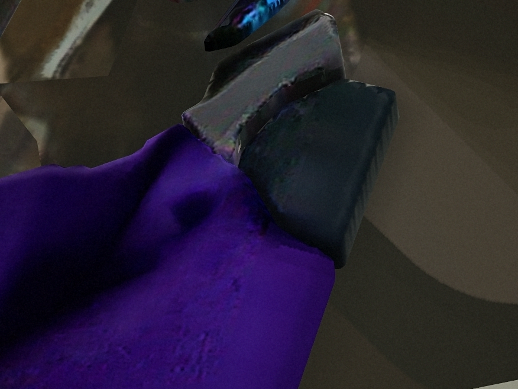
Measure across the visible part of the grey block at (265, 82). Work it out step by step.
Physical size ≈ 6.0 cm
Edges: (197, 139), (336, 25)
Size in pixels = √((336 − 197)² + (139 − 25)²) = 180 px
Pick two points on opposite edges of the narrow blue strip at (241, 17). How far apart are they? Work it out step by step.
Physical size ≈ 1.3 cm
Edges: (231, 4), (253, 32)
Size in pixels = √((253 − 231)² + (32 − 4)²) = 36 px
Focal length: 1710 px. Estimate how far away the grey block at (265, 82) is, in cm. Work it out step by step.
Distance from the camera = focal length × physical size / size in pixels = 1710 × 6.0 / 180 = 57.0 cm
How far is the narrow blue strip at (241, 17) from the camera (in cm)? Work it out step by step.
Distance from the camera = focal length × physical size / size in pixels = 1710 × 1.3 / 36 = 61.8 cm
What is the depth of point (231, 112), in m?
0.57
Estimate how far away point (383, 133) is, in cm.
58.4
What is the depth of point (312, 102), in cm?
58.2
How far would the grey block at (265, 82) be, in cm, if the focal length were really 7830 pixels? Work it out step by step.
Distance from the camera = focal length × physical size / size in pixels = 7830 × 6.0 / 180 = 261.0 cm
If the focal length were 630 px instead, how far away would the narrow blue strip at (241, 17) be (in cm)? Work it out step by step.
Distance from the camera = focal length × physical size / size in pixels = 630 × 1.3 / 36 = 22.8 cm
